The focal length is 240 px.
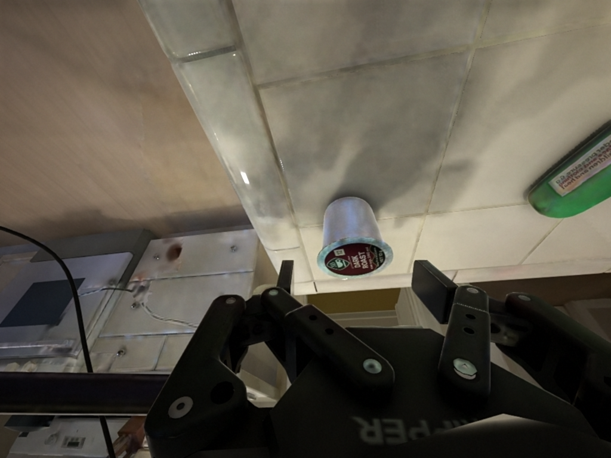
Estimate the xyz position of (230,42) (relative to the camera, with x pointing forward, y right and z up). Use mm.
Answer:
(111, -34, 85)

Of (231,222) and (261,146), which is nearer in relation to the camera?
(261,146)

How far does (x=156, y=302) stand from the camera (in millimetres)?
1278

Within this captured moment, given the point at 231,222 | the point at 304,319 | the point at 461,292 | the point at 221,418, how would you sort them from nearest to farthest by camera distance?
the point at 221,418 → the point at 304,319 → the point at 461,292 → the point at 231,222

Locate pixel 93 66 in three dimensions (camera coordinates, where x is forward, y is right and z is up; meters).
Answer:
(0.929, -0.809, 0.622)

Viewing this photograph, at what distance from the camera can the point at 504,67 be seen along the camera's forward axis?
117 millimetres

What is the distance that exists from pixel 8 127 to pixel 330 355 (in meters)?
1.807

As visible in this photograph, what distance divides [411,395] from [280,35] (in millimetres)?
145

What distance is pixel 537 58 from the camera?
114mm

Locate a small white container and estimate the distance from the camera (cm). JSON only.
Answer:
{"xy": [343, 221], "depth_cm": 16.2}

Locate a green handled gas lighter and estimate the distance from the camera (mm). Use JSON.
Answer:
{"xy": [566, 186], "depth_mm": 150}

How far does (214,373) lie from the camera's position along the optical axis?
7.1cm

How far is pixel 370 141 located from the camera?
0.147 metres

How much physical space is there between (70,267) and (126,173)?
0.709 metres

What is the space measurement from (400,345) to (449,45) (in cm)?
13.1

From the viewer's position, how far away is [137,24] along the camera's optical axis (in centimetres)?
83.2

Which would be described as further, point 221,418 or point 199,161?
point 199,161

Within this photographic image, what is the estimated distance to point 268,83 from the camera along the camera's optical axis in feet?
0.407

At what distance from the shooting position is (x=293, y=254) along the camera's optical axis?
24.0 centimetres
